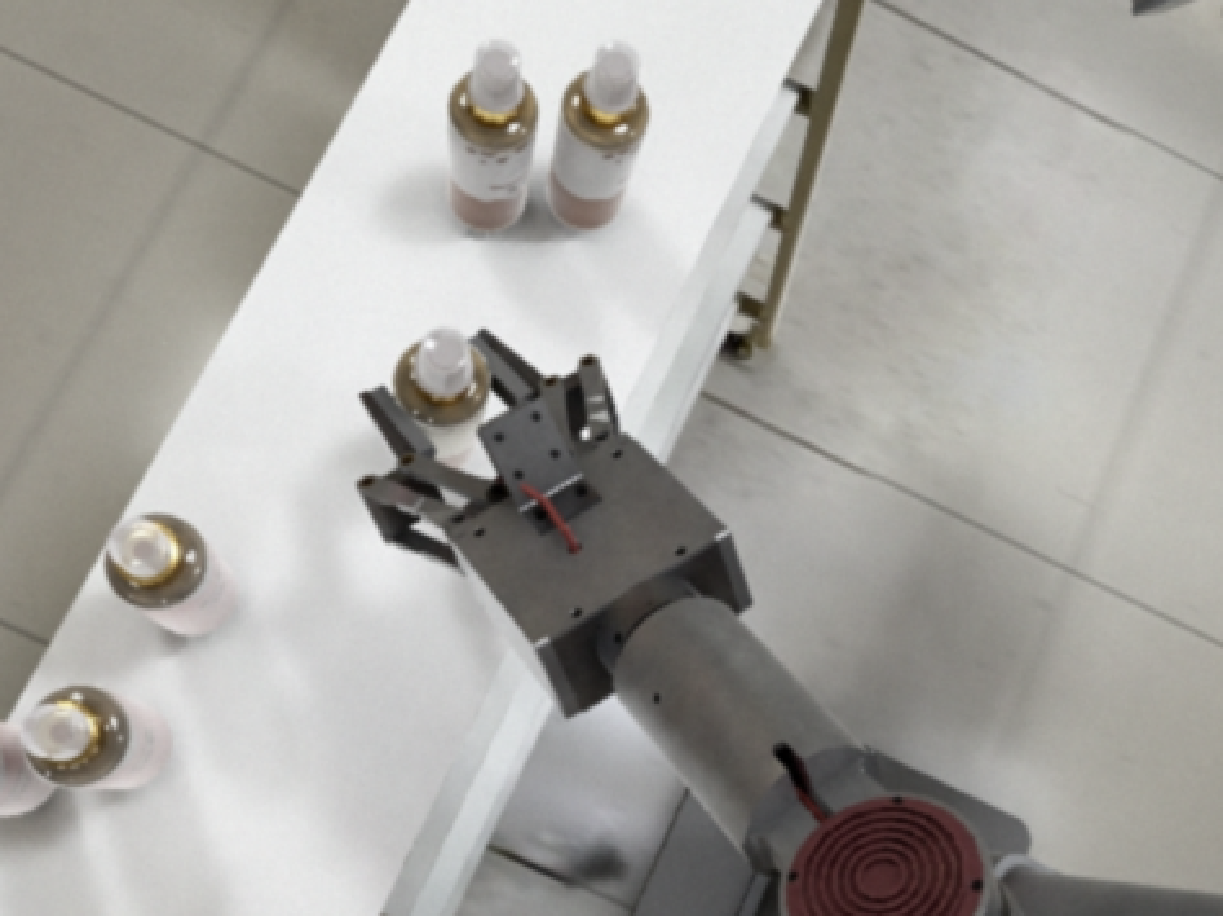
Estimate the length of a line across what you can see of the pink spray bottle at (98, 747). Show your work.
Real size ≈ 4.0 cm
Endpoints: (88, 789), (111, 693)
Size in the image = √((111 - 88)² + (789 - 693)²) = 99 px
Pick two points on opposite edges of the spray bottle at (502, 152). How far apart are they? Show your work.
Real size ≈ 4.0 cm
Endpoints: (447, 147), (532, 156)
Size in the image = √((532 - 447)² + (156 - 147)²) = 85 px
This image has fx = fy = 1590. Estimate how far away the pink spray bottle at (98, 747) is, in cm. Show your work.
Distance = focal length · real size / size in the image = 1590 · 4.0 / 99 = 64.2 cm
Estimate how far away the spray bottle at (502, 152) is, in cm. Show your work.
Distance = focal length · real size / size in the image = 1590 · 4.0 / 85 = 74.8 cm
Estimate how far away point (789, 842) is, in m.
0.476
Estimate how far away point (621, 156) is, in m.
0.761
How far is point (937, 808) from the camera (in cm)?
47.0
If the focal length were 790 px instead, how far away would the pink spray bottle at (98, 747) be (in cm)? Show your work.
Distance = focal length · real size / size in the image = 790 · 4.0 / 99 = 31.9 cm
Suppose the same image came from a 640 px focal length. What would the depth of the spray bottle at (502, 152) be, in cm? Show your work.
Distance = focal length · real size / size in the image = 640 · 4.0 / 85 = 30.1 cm
